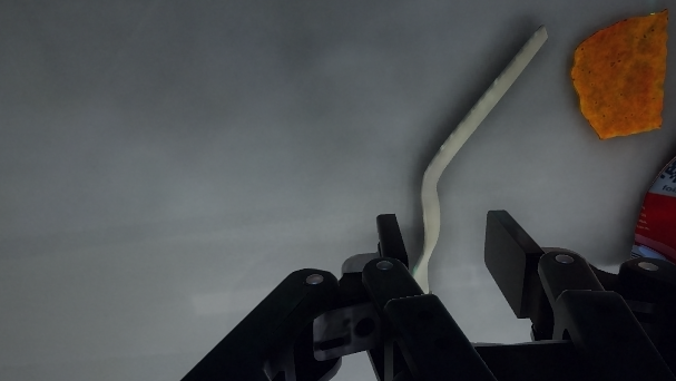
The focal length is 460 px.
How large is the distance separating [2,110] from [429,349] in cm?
18.7

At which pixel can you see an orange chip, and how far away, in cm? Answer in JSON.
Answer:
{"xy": [623, 85], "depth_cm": 17.1}

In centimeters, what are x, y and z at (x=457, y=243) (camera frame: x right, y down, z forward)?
(5.1, 2.3, 19.6)

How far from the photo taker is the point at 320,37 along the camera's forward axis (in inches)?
6.69

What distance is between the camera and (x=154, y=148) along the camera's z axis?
185mm

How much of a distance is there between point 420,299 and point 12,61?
0.575 feet

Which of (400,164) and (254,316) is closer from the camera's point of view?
(254,316)

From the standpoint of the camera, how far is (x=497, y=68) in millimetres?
172

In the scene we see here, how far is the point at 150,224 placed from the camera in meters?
0.196

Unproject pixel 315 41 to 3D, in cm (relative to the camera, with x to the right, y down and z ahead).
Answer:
(-0.8, -5.5, 17.1)

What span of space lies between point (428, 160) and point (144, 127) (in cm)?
11.3

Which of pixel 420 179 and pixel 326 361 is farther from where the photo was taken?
pixel 420 179

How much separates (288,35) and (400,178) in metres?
0.070

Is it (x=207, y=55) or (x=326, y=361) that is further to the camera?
(x=207, y=55)

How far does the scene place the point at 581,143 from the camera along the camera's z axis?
18.1 centimetres

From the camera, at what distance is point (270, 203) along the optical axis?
0.192 meters

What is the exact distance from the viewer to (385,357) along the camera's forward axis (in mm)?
104

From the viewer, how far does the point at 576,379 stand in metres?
0.082
